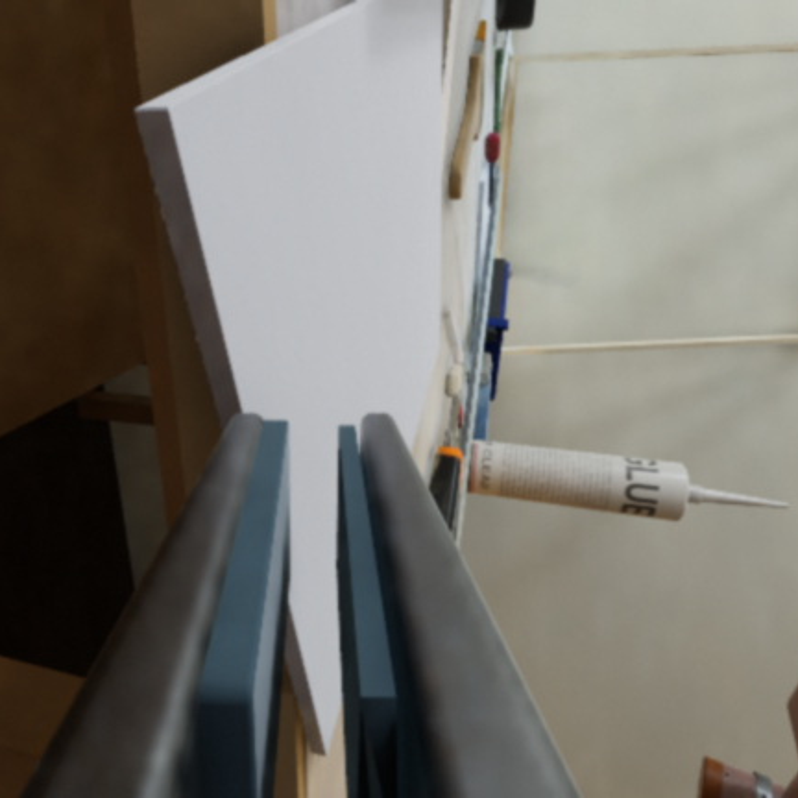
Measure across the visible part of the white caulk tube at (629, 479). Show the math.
True span: about 5.4 cm
Opposite edges: (625, 513), (632, 458)
Span in pixels = sqrt((632 - 625)^2 + (513 - 458)^2) = 55 px
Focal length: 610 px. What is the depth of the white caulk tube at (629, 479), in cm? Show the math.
Distance from the camera = focal length * true span / span in pixels = 610 * 5.4 / 55 = 59.9 cm
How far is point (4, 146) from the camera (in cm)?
85.8
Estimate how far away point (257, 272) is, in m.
0.09
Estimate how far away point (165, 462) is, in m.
0.27
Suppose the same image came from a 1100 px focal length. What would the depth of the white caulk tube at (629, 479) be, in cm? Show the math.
Distance from the camera = focal length * true span / span in pixels = 1100 * 5.4 / 55 = 108.0 cm
